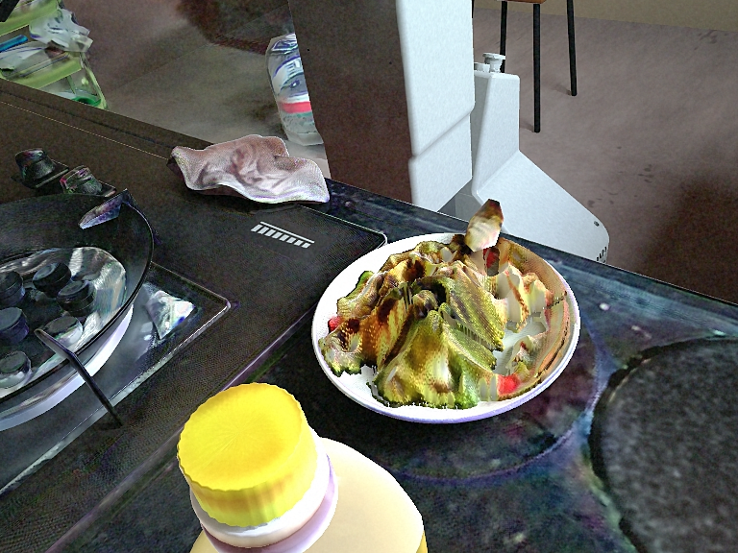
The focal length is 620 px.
> What's the camera's distance to the yellow bottle cap in cm?
13.3 cm
> Which one is less deep in the scene, the white bowl @ (364, 267) or the knob @ (33, 160)?
the white bowl
> How wide must the gripper open to fit around the yellow bottle cap in cm?
2.7 cm
